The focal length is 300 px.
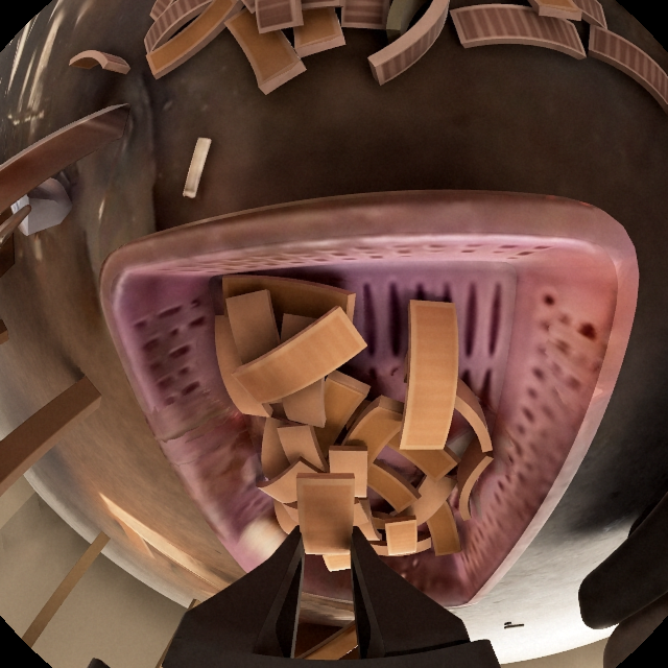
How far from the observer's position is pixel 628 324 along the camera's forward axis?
2.45 inches

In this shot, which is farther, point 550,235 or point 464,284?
point 464,284

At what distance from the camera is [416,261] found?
0.407 feet

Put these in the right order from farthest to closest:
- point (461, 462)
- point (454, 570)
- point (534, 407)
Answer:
1. point (454, 570)
2. point (461, 462)
3. point (534, 407)

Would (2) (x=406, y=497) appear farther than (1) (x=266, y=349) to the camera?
Yes

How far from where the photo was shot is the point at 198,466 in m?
0.16

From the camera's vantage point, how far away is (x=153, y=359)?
12.9 centimetres

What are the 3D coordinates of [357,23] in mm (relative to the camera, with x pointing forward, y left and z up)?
(83, -11, 139)

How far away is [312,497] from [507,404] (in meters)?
0.10

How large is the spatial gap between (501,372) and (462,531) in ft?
0.48

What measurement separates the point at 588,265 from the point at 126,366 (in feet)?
0.62

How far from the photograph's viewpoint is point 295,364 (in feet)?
0.42

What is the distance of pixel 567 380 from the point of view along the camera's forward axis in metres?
0.09

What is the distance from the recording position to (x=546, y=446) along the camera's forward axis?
0.324 ft

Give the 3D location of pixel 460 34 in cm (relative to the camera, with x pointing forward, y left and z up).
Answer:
(7.6, -5.5, 13.1)

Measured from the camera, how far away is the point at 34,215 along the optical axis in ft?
0.40
